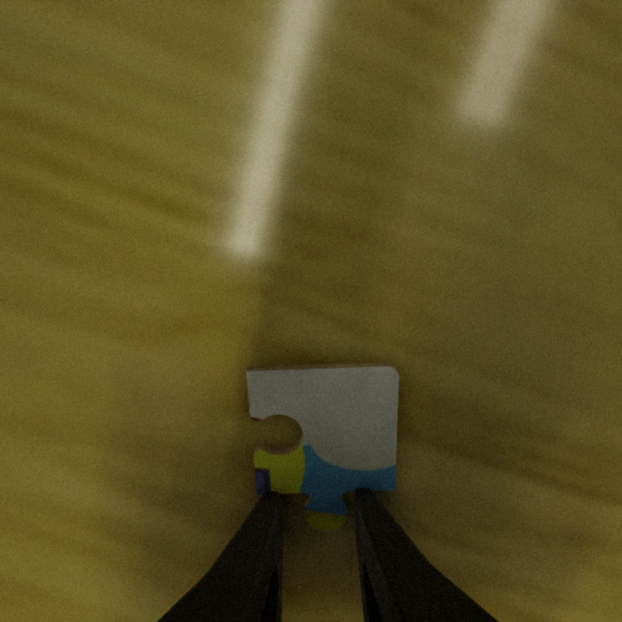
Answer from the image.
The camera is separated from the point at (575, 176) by 8.0 centimetres.
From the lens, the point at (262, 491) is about 9.8 centimetres away.
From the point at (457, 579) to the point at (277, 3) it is 12.8 centimetres.
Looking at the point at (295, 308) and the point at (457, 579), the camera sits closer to the point at (295, 308).
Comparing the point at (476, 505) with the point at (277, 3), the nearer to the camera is the point at (277, 3).
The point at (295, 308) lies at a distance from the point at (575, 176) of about 5.5 centimetres.
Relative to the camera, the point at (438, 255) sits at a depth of 8.4 centimetres.
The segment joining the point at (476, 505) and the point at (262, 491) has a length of 4.9 centimetres.
